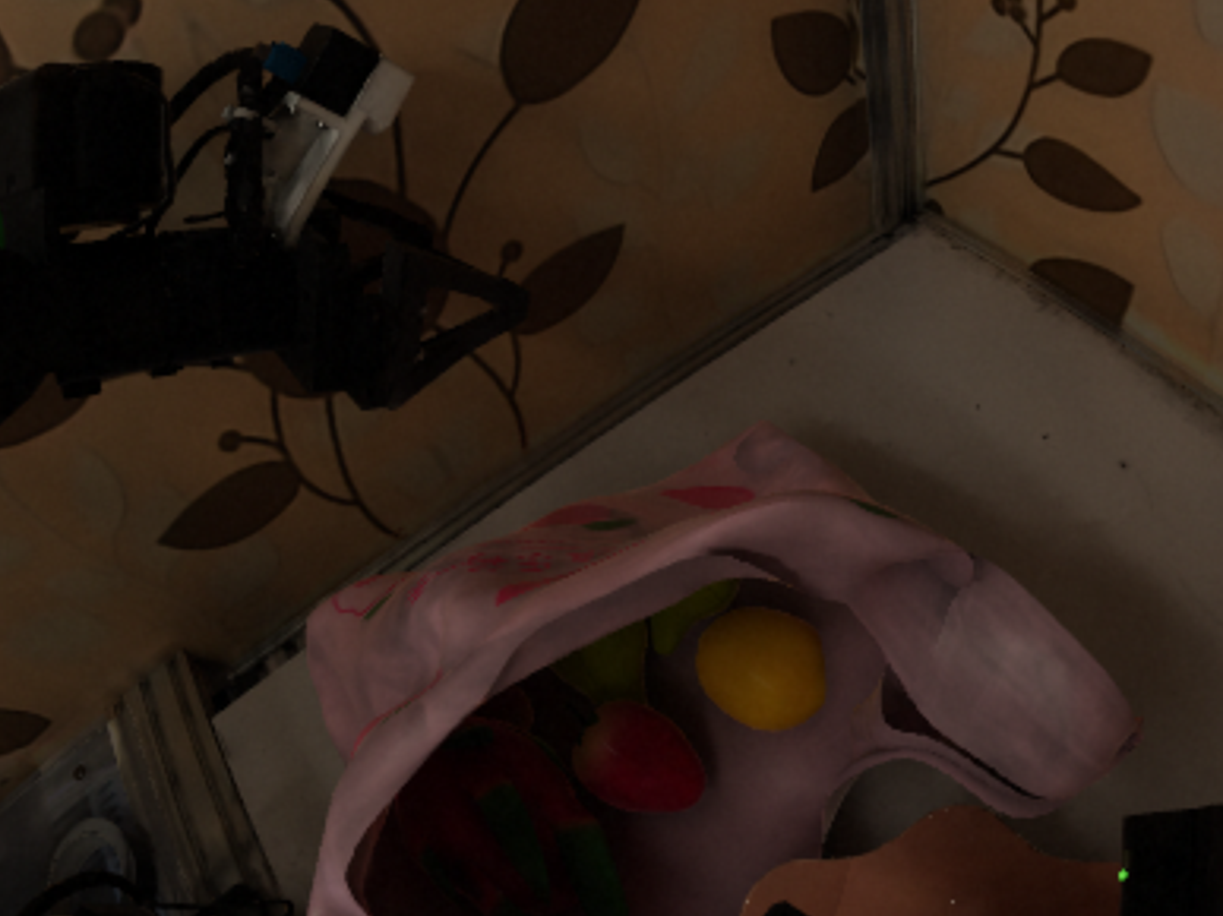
object width the yellow lemon at column 775, row 674 = 7 cm.
spatial distance the red dragon fruit at column 475, row 784 to the yellow lemon at column 775, row 674 = 16 cm.
camera depth of the yellow lemon at column 775, row 674 = 45 cm.
